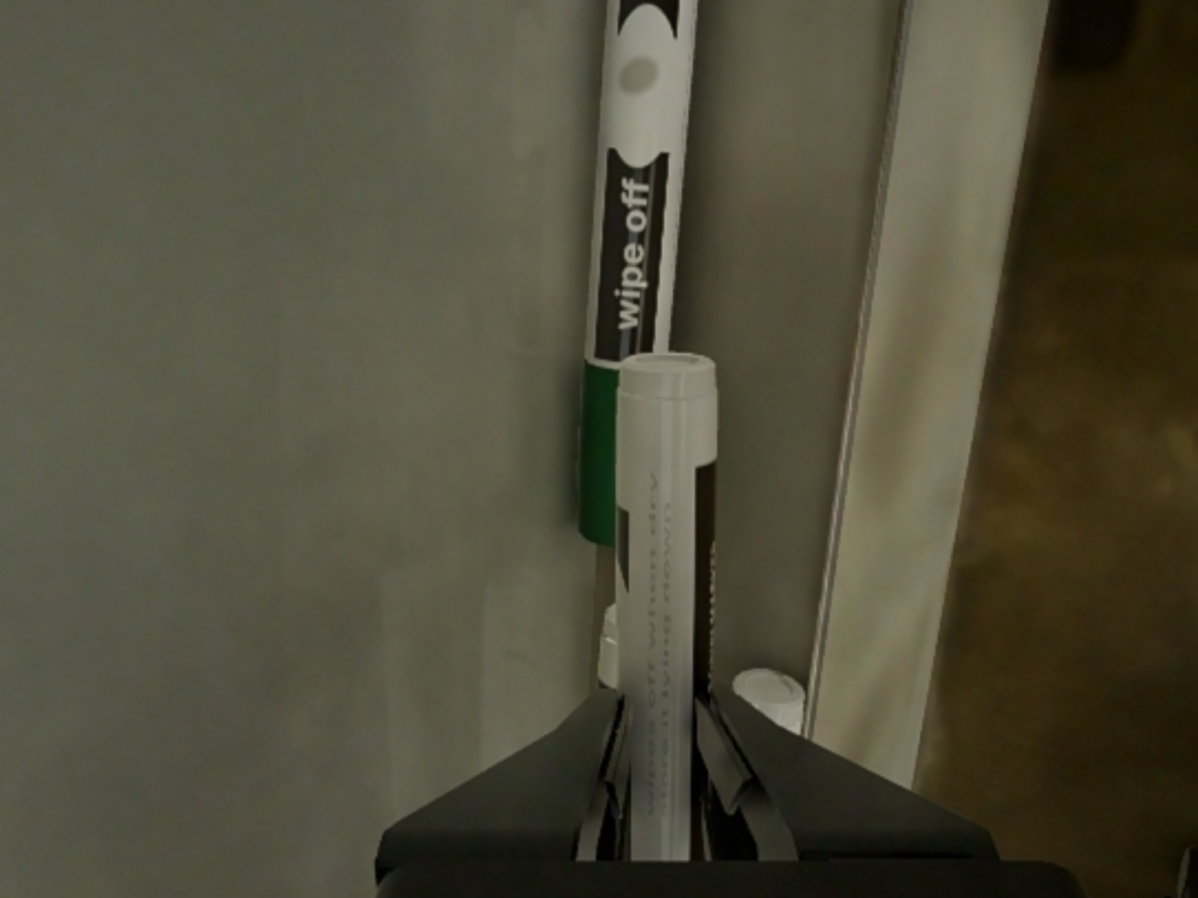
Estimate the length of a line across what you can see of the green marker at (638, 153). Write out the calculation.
Physical size ≈ 1.7 cm
Endpoints: (597, 151), (683, 157)
Size in pixels = √((683 − 597)² + (157 − 151)²) = 86 px
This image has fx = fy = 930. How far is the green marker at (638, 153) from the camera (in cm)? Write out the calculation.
Distance from the camera = focal length × physical size / size in pixels = 930 × 1.7 / 86 = 18.4 cm
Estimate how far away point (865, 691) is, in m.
0.690
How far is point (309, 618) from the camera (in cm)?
14.2
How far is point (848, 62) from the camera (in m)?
0.170
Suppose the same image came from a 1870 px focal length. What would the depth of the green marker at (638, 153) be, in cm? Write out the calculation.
Distance from the camera = focal length × physical size / size in pixels = 1870 × 1.7 / 86 = 37.0 cm
